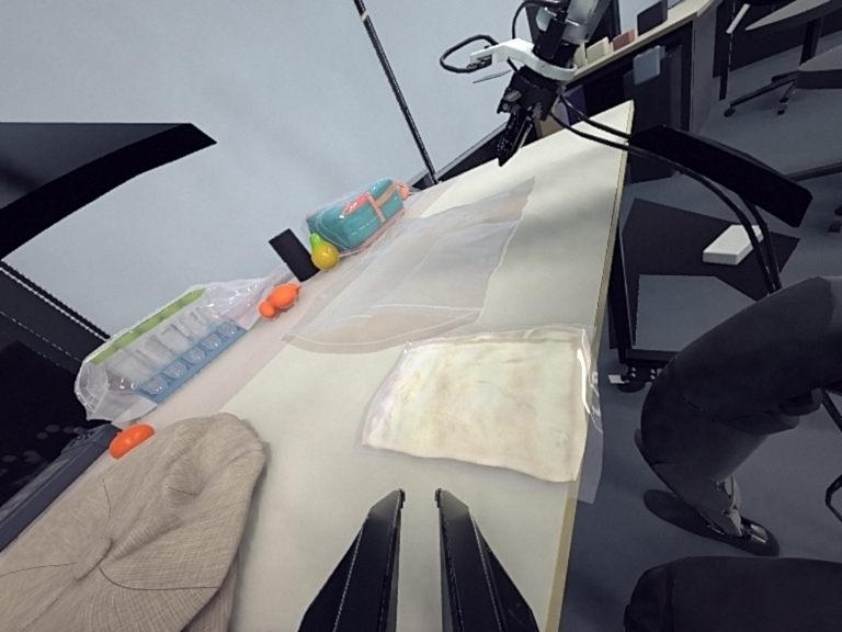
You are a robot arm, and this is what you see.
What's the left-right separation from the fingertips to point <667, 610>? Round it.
right by 20 centimetres
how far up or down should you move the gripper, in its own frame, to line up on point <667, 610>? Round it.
down by 18 centimetres
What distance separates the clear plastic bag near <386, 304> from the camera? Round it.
26 centimetres
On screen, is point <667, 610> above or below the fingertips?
below
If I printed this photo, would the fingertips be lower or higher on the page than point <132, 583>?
higher
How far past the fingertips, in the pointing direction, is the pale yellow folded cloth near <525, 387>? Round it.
6 centimetres
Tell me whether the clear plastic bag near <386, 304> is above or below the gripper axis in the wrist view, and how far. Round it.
up by 6 centimetres
